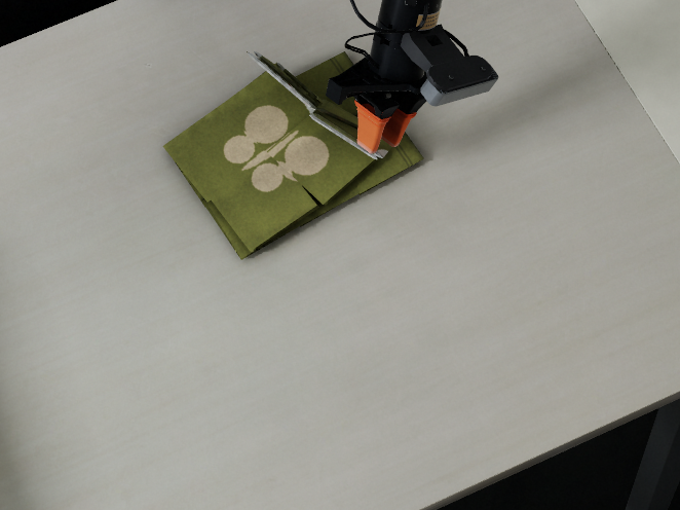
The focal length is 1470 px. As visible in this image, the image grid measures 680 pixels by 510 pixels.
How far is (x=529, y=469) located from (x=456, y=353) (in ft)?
2.52

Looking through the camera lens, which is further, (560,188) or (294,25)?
(294,25)

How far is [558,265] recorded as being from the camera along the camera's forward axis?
1.51 meters

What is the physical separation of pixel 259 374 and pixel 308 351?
5.5cm

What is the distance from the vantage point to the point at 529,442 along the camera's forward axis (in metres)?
1.43

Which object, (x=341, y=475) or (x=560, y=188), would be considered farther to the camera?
(x=560, y=188)

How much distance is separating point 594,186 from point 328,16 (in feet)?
1.20

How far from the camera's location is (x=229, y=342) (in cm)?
150.2

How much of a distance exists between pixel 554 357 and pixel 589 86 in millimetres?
322

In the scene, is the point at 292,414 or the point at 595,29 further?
the point at 595,29

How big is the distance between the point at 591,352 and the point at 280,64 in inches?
18.91

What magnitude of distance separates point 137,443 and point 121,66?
0.45 meters

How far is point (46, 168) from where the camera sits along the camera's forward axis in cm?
161.2

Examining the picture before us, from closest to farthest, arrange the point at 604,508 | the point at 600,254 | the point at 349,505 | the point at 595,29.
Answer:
the point at 349,505, the point at 600,254, the point at 595,29, the point at 604,508

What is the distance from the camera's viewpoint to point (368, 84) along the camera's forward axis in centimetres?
142.6

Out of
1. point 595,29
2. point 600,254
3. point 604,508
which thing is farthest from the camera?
point 604,508

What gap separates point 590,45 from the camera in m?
1.63

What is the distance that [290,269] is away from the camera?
153.4 cm

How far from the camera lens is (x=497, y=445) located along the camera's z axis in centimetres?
143.1

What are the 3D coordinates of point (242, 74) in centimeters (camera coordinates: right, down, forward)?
(-10.9, -20.2, 164.6)

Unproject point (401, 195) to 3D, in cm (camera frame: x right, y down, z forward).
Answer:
(6.5, -6.3, 156.2)

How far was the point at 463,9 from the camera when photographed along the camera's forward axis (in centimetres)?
166.2

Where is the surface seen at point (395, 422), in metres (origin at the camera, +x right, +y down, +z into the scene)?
(0.055, 0.165, 1.450)
